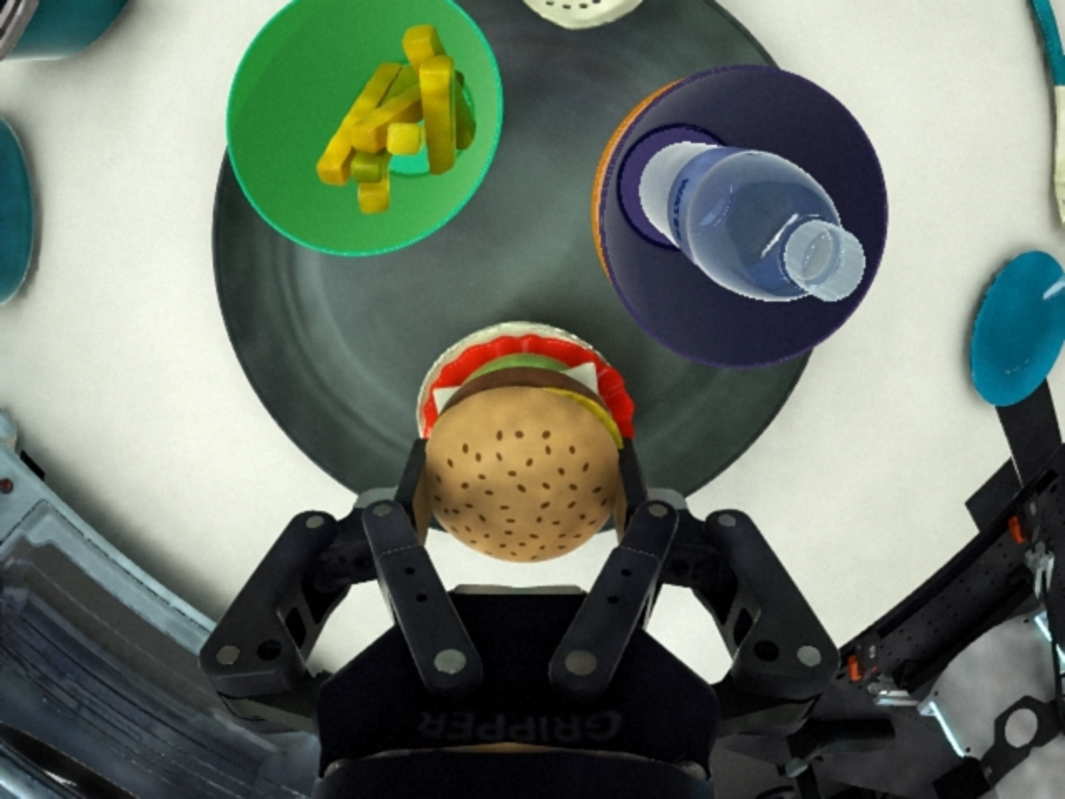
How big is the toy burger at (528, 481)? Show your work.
Real size ≈ 7.8 cm
Edge pixels: (528, 334), (528, 562)
Apparent size = 562 − 334 = 228 px
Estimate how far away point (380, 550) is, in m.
0.128
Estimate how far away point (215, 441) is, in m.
0.268
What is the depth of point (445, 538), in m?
0.296
